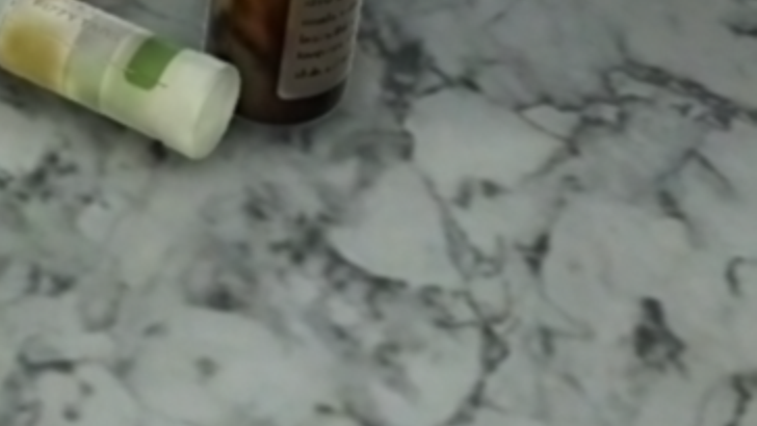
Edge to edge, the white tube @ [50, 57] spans 0.03 metres.
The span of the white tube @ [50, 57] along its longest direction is 0.08 metres.
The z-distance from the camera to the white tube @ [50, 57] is 1.24 metres.
